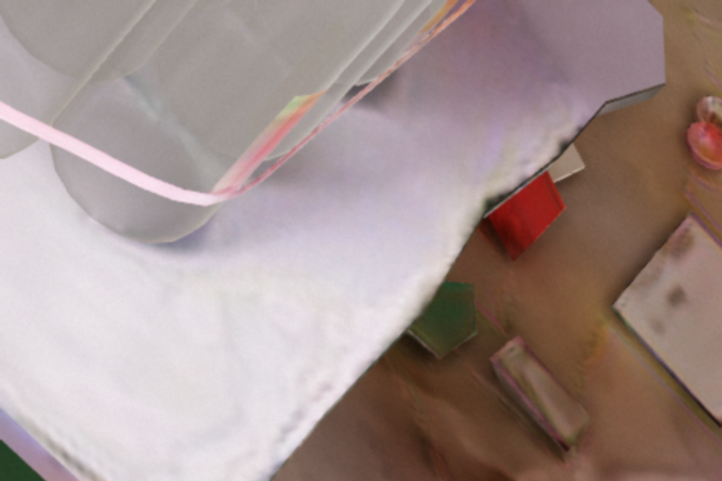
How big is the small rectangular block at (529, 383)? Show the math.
True span ≈ 6.0 cm
Edges: (499, 349), (578, 437)
Apparent span = √((578 − 499)² + (437 − 349)²) = 118 px
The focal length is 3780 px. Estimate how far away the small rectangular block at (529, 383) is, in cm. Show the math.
Depth = focal length × true span / apparent span = 3780 × 6.0 / 118 = 192.2 cm
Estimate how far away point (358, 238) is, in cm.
148.8
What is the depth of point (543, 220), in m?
1.949
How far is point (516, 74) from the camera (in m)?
1.595
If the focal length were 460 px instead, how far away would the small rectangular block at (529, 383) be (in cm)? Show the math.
Depth = focal length × true span / apparent span = 460 × 6.0 / 118 = 23.4 cm
